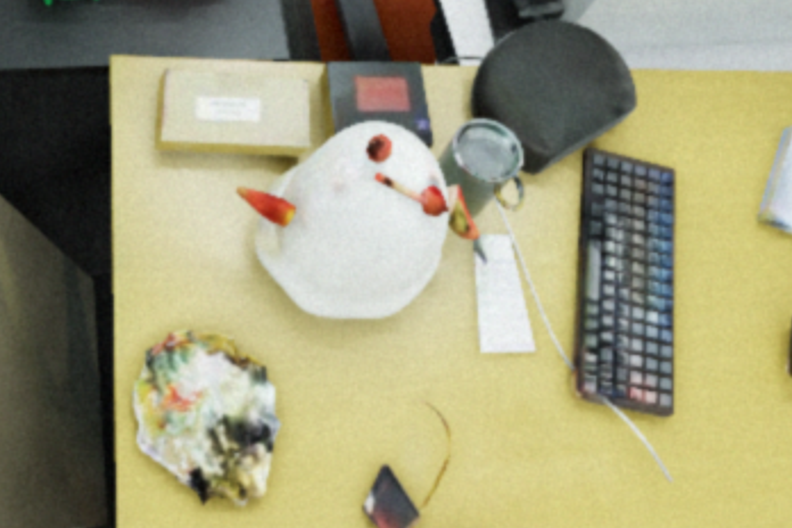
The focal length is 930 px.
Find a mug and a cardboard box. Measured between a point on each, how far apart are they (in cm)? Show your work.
Mug: at (479, 155), depth ≈ 101.1 cm
Cardboard box: at (35, 358), depth ≈ 127.5 cm
Offset in the image plane ≈ 65.6 cm
Depth offset = 127.5 − 101.1 = 26.4 cm
Distance = √(offset in the image plane² + depth offset²) = √(65.6² + 26.4²) = 70.7 cm
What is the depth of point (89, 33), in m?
1.08
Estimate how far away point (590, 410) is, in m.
1.08
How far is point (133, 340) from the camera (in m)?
0.95
